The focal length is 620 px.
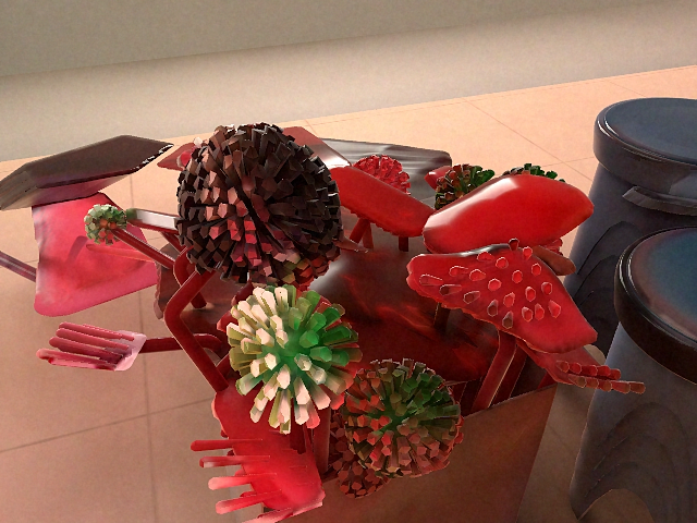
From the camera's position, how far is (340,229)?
454mm

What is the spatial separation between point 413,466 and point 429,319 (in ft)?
0.598

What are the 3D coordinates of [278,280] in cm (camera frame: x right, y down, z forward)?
(-4.9, 1.3, 43.3)

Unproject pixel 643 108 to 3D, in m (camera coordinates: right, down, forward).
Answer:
(0.416, -0.216, 0.872)

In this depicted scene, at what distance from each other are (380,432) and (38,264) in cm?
85.1

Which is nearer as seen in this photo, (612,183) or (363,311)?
(363,311)

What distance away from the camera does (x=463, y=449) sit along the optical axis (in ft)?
1.806

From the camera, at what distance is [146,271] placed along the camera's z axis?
1.016m

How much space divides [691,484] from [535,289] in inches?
14.16

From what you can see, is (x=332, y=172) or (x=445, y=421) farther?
(x=332, y=172)

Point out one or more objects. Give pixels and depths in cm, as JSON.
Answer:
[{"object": "dark brown spiky ball", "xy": [269, 197], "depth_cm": 40.7}]

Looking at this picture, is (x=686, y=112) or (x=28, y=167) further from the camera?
(x=28, y=167)

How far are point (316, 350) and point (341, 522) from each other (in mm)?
221

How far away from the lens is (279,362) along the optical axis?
1.282 feet

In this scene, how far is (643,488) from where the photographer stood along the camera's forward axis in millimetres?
714

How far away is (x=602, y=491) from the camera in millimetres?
772

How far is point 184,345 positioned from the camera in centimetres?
48.0

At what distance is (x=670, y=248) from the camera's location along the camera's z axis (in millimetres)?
690
